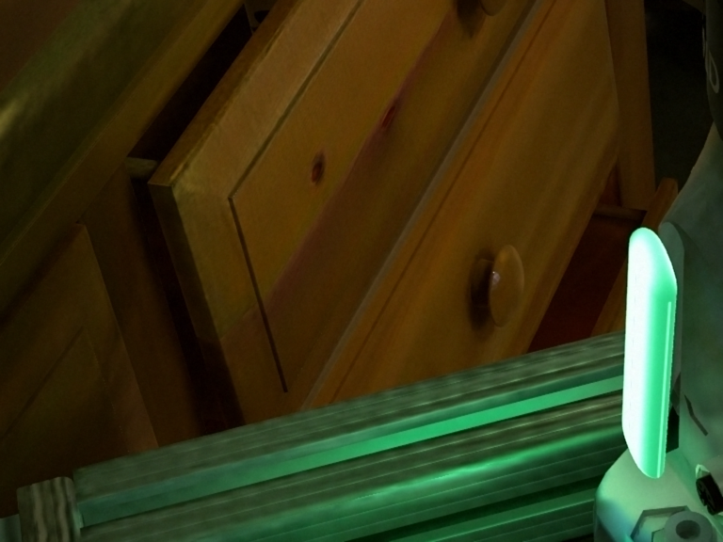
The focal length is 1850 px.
The camera is separated from the spot at <220, 349> by twenty-eight inches.
The real-world distance between the spot at <220, 349> and the spot at <377, 212> is approximately five inches.
With the spot at <29, 424> set to zero depth, the spot at <287, 376> sits at five inches.
From the lens, the spot at <377, 212> is about thirty-three inches away.
Along the camera's viewing axis, the spot at <119, 233> is twenty-seven inches out.
